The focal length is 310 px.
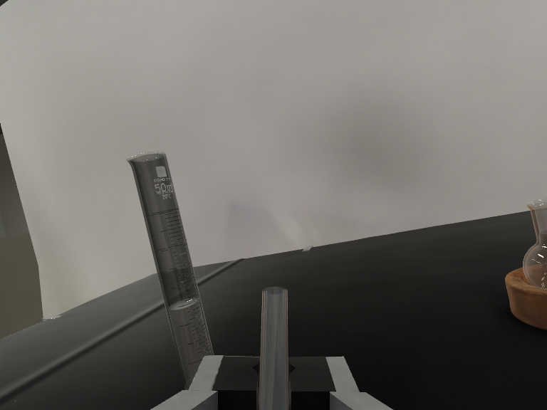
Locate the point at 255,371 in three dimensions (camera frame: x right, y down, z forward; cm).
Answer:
(-0.4, 3.9, 7.2)

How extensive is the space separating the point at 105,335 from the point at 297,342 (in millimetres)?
330

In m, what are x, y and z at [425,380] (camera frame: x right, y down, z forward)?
(0.105, 0.121, 0.213)

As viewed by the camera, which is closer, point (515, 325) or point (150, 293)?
point (515, 325)

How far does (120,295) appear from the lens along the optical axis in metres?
0.778

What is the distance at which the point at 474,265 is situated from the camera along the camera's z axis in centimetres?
40.7

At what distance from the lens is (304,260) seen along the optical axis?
2.212 ft

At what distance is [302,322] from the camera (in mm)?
356

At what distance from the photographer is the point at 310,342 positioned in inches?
12.05

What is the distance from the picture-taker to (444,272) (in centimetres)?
41.0

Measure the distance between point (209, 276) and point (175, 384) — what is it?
455 millimetres

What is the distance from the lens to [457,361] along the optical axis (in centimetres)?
22.5

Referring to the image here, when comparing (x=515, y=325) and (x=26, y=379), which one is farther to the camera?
(x=26, y=379)

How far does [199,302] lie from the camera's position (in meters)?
0.235

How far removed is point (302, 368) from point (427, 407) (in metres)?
0.168

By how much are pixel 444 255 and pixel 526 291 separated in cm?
24.5

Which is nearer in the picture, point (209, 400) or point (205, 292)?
point (209, 400)
